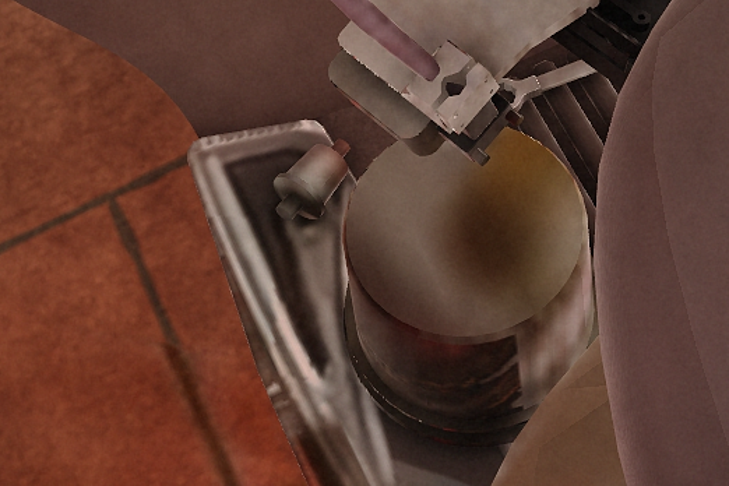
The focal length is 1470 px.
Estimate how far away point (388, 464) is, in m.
0.695
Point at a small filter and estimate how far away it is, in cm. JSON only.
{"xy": [306, 179], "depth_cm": 73.1}
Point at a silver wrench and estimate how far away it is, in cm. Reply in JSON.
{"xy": [583, 70], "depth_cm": 75.4}
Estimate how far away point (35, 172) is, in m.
1.202
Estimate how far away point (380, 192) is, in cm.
62.4
